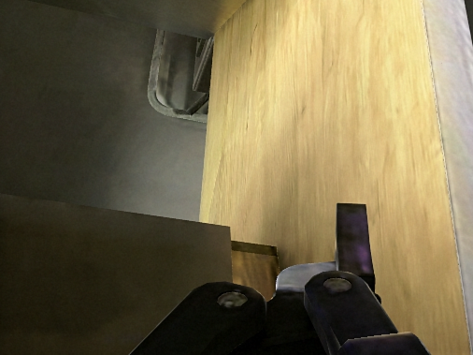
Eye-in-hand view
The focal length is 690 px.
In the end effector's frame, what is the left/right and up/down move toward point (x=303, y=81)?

It's 4.5 cm left and 5.5 cm down in the gripper's frame.

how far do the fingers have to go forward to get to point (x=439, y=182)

About 15.3 cm along the axis.

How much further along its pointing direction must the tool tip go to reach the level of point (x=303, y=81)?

That'd be 42.0 cm.

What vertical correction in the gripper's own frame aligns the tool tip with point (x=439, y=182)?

Move the gripper 4.3 cm down.

